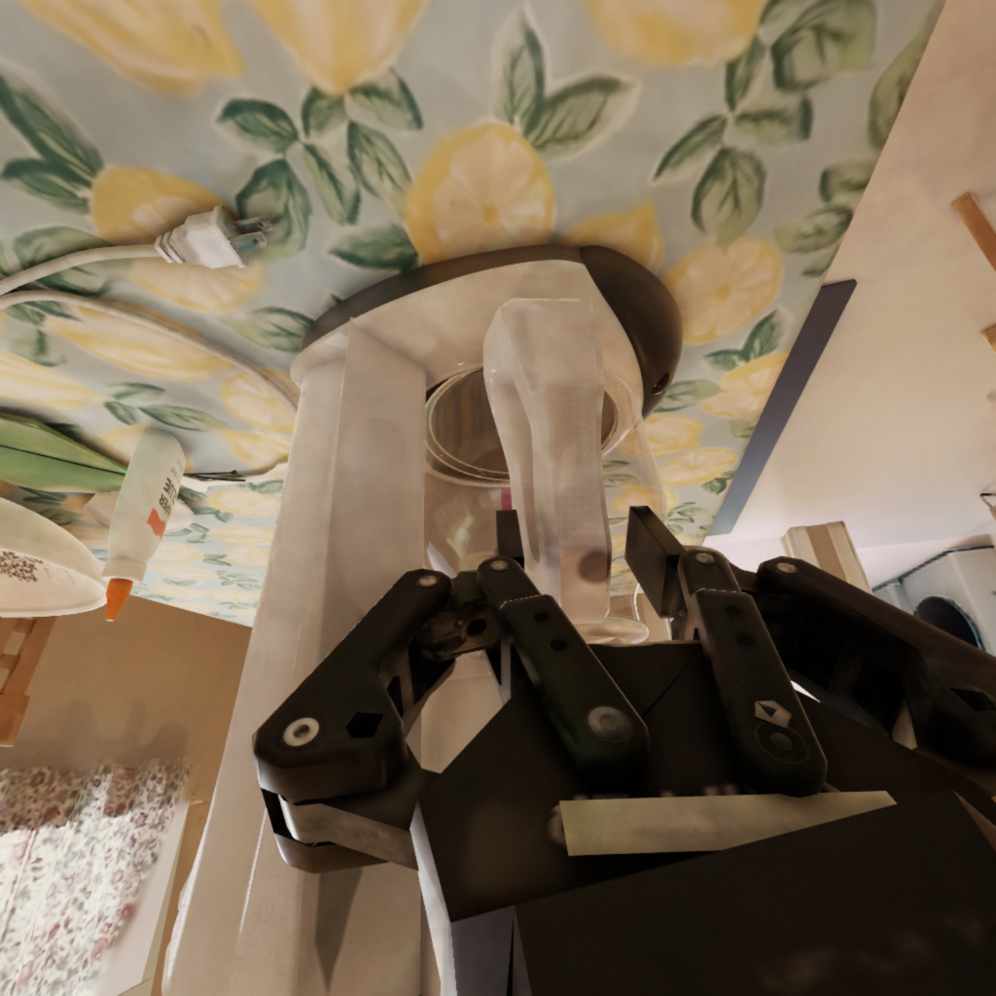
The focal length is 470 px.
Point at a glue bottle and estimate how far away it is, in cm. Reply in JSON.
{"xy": [154, 472], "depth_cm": 36.1}
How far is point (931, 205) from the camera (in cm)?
103.5
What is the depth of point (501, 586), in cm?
11.5
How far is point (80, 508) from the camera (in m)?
0.491
